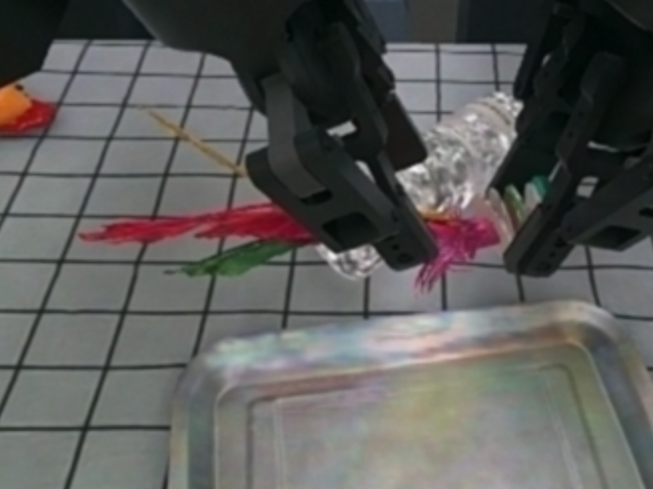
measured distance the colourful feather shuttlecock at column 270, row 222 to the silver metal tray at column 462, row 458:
6.6 inches
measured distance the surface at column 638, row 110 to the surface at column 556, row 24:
3.4 inches
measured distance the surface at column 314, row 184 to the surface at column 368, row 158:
1.6 inches
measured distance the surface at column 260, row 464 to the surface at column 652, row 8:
11.3 inches
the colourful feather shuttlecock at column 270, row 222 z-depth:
12.8 inches
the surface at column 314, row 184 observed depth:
9.3 inches
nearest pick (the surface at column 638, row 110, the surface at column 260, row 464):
The surface at column 638, row 110
